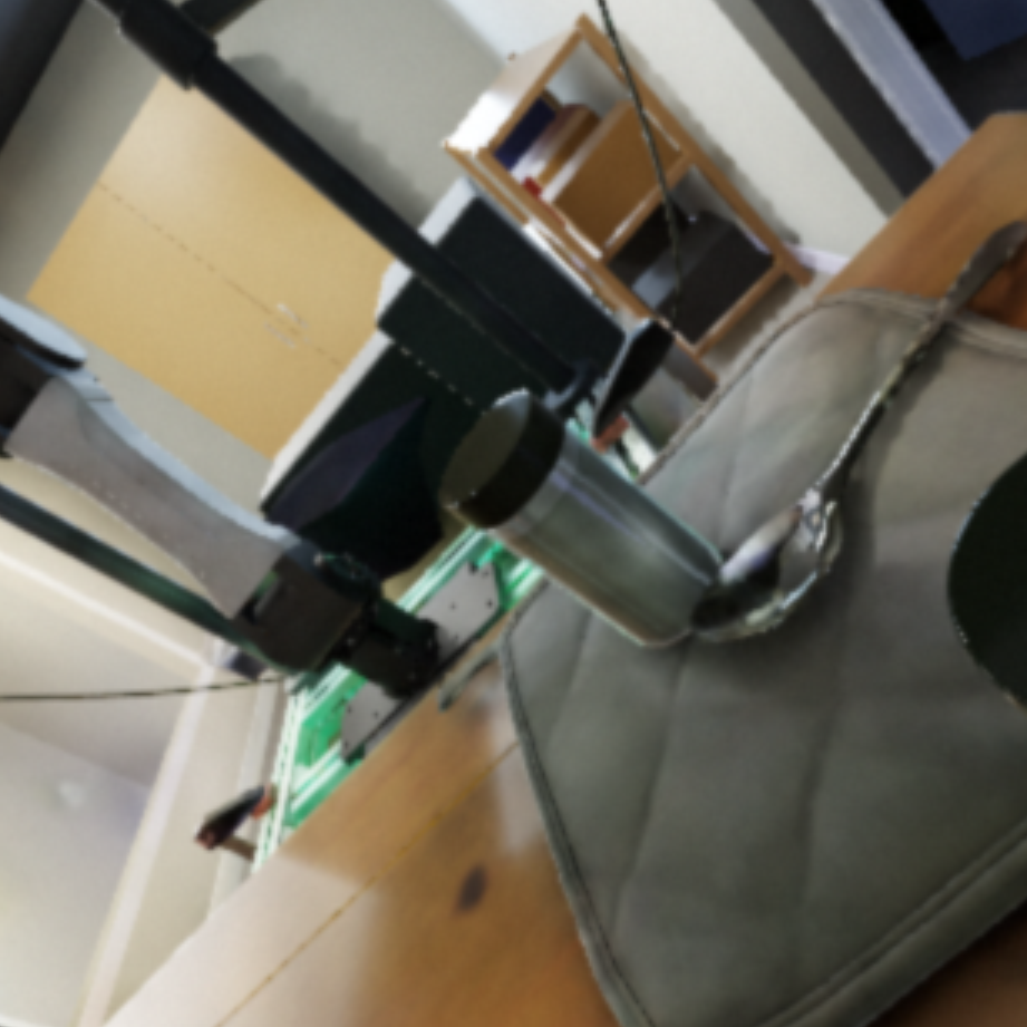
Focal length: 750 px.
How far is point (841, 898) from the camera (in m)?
0.17
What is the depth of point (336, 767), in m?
0.66
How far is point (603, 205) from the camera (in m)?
1.89
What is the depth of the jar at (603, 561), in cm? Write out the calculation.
Actual size ≈ 4.0 cm
Opposite edges: (576, 598), (652, 497)
Apparent size = √((652 − 576)² + (598 − 497)²) = 126 px
Distance from the camera = focal length × actual size ÷ apparent size = 750 × 4.0 ÷ 126 = 23.8 cm
